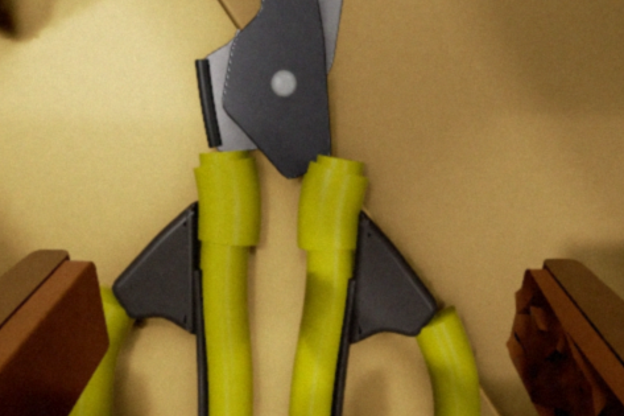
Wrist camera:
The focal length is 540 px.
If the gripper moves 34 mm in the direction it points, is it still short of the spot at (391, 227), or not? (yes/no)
yes

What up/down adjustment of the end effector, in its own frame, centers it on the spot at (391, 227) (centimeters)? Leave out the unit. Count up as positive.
-1.4

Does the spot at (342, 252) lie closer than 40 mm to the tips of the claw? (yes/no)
no

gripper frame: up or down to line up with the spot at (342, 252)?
down

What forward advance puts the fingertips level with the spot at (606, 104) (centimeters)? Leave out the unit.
6.3

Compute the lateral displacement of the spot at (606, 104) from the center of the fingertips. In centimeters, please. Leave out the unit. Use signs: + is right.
6.2

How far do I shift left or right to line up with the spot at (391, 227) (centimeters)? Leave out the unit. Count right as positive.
1.7

